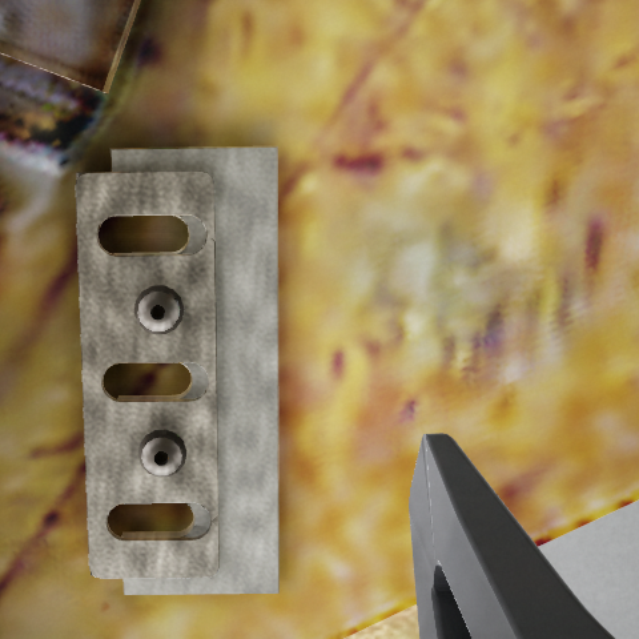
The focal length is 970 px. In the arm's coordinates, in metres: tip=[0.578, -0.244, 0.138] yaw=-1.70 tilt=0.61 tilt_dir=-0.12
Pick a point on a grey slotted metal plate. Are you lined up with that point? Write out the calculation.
Grey slotted metal plate: pixel (187, 450)
Spot straight below the gripper: (206, 371)
Offset right in the image ≈ -0.004 m
Offset up in the image ≈ -0.015 m
Image right, in the arm's axes = (cos(yaw), sin(yaw)) = (cos(-1.70), sin(-1.70)) = (-0.129, -0.992)
Image up, in the arm's axes = (-sin(yaw), cos(yaw)) = (0.992, -0.129)
Move = offset right × image right + offset up × image up = -0.004 × (-0.129, -0.992) + (-0.015) × (0.992, -0.129) = (-0.014, 0.006) m
Goal = tip + move = (0.578, -0.244) + (-0.014, 0.006) = (0.564, -0.238) m
Length of the move = √((-0.014)² + 0.006²) = 0.015 m
Lined up (within 0.02 m)? 0.015 < 0.02, so yes
